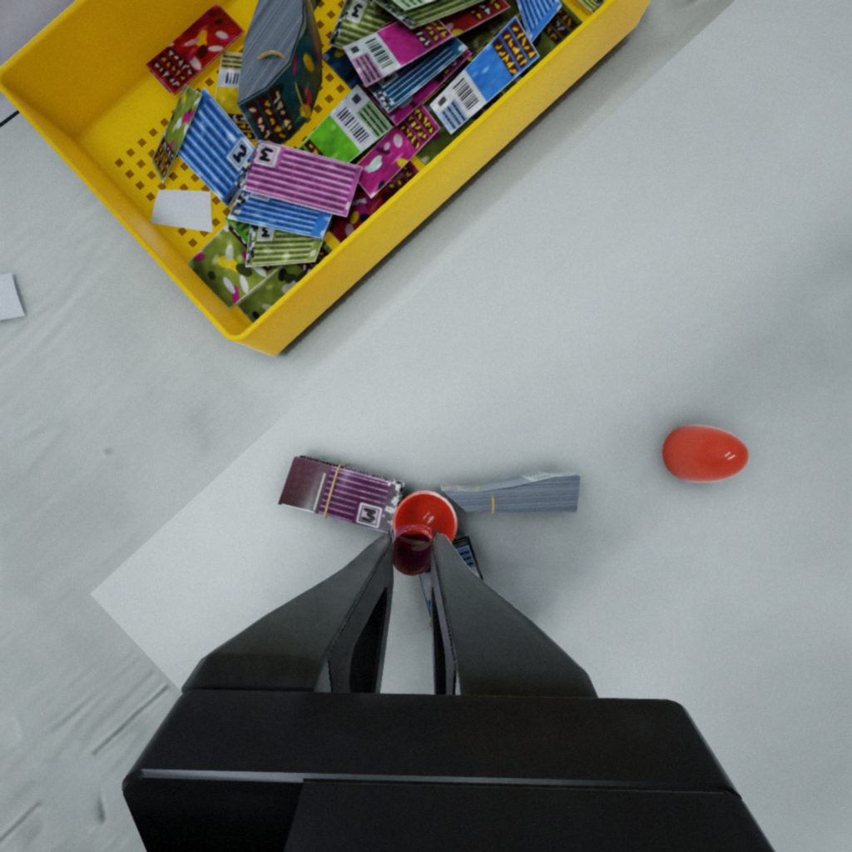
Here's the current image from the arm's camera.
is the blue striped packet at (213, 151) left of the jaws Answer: Yes.
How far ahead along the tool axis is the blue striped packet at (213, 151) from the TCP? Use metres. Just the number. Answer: 0.094
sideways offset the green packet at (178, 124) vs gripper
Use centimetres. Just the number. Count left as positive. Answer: +11.0
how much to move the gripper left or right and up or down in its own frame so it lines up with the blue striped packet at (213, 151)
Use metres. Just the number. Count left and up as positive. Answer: [+0.094, +0.149]
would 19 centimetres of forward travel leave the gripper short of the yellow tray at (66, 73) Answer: No.
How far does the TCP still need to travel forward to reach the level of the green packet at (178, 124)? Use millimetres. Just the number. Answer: 97
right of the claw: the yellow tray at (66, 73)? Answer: No.
